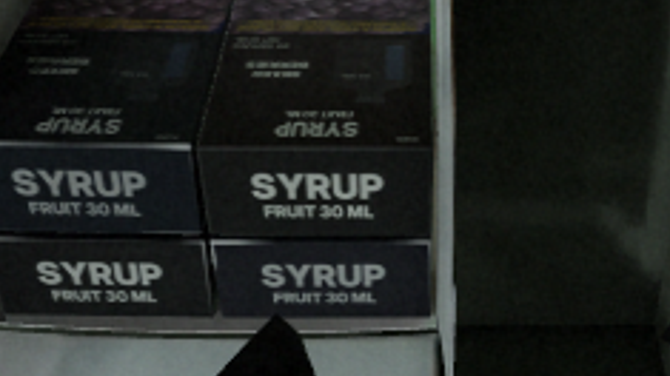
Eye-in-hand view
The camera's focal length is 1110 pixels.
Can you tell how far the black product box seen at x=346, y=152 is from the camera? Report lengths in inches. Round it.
10 in

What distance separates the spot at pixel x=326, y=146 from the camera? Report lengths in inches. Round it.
10 in

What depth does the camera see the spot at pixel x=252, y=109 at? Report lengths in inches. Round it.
10 in

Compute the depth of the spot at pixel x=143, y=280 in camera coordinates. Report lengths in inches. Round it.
11 in

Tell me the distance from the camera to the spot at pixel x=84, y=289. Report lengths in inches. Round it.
11 in

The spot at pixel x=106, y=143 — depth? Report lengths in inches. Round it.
10 in

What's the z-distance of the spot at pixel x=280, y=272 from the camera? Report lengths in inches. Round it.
11 in

